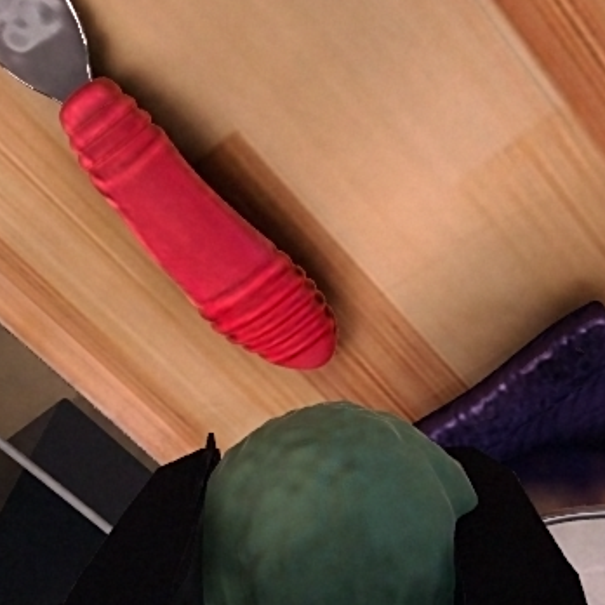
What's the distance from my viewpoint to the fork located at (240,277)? Around 19.3 cm.
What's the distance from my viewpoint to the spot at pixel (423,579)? That's 12.7 cm.
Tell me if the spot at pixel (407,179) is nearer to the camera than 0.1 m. no
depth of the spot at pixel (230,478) About 14.1 cm.
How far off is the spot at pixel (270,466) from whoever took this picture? 13.5 cm.
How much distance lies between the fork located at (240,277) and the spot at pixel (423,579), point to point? Roughly 8.5 cm in a straight line.
